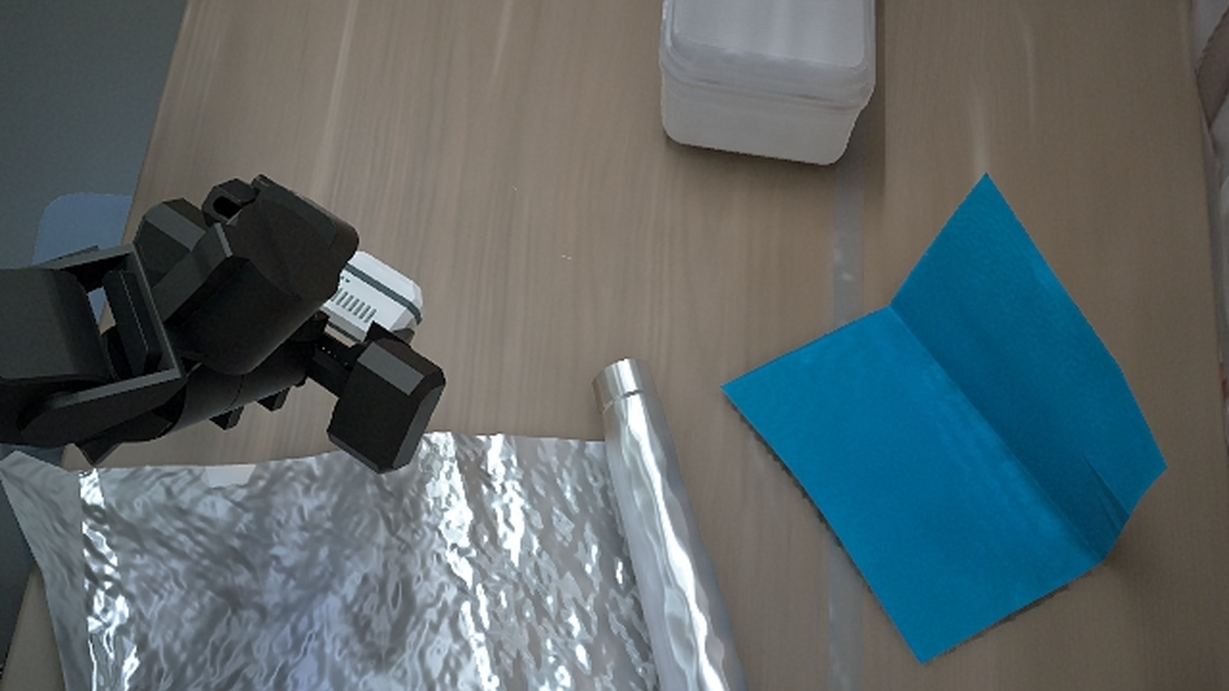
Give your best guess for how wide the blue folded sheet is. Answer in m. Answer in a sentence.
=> The span of the blue folded sheet from edge to edge is 0.20 m.
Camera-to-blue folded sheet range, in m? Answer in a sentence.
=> The distance between the lens and the blue folded sheet is 1.21 m.
